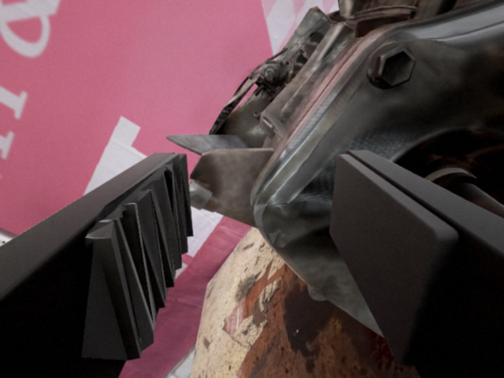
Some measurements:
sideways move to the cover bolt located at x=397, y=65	Right 46mm
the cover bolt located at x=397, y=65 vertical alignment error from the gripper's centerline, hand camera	Up 39mm
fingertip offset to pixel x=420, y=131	Right 62mm, up 16mm, forward 26mm
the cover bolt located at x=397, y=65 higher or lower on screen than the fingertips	Higher
